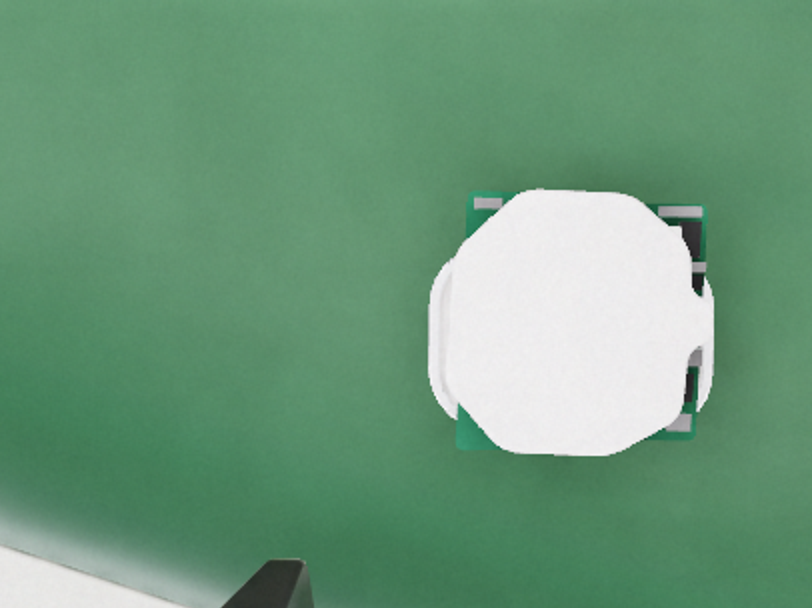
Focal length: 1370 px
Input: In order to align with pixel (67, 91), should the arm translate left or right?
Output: Horizontally, pixel (67, 91) is offset from the gripper to the left.
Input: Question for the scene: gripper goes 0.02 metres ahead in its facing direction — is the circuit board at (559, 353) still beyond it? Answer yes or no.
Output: yes
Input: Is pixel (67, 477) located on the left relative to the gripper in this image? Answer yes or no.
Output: yes
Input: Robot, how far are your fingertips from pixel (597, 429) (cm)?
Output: Straight-line range from the fingertips to pixel (597, 429): 4.4 centimetres.
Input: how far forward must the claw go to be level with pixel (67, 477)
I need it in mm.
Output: Along the tool axis, pixel (67, 477) sits beyond the tool tip by 81 millimetres.
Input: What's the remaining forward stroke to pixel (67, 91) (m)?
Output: The remaining forward travel before the fingers are even with pixel (67, 91) is 0.119 metres.
